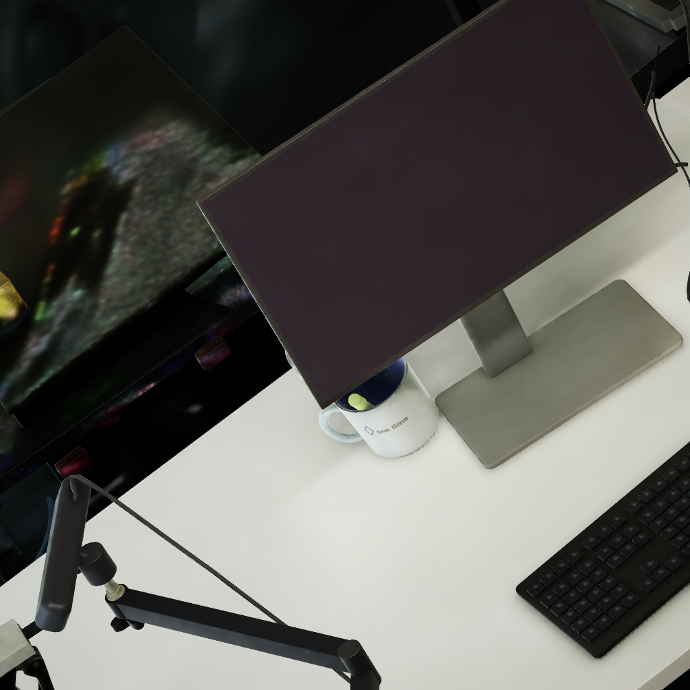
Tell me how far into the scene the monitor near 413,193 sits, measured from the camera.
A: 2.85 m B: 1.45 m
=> A
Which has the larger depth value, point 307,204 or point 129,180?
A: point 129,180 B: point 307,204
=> A
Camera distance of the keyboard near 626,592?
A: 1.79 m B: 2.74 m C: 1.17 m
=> B
